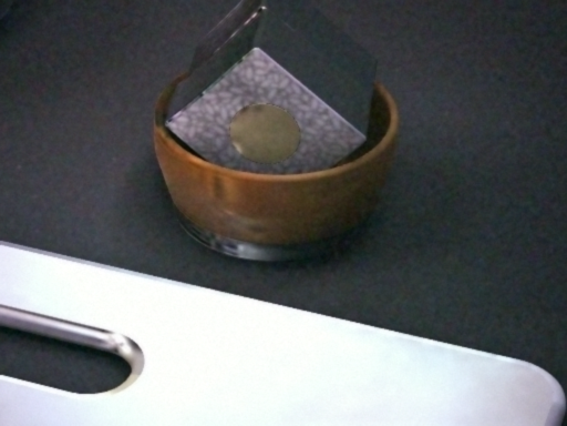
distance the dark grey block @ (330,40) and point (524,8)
5.3 inches
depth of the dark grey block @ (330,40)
20.2 inches
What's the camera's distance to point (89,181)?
21.3 inches
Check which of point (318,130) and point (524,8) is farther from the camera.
point (524,8)
